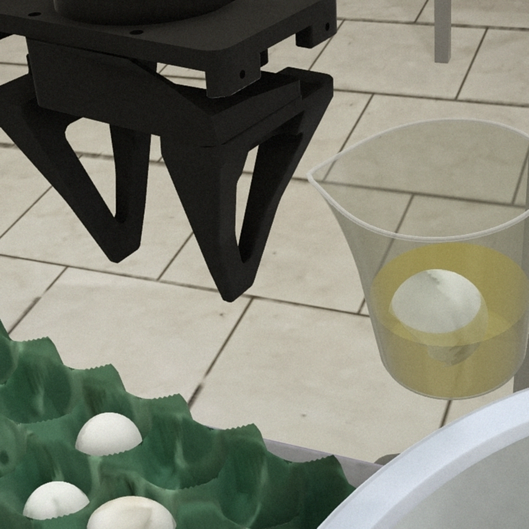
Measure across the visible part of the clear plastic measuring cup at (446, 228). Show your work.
True size ≈ 13.1 cm
Endpoints: (404, 124), (508, 380)
Size in pixels = √((508 − 404)² + (380 − 124)²) = 276 px
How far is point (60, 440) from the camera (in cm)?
52.8
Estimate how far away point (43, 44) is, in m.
0.275
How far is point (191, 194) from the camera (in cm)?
27.7
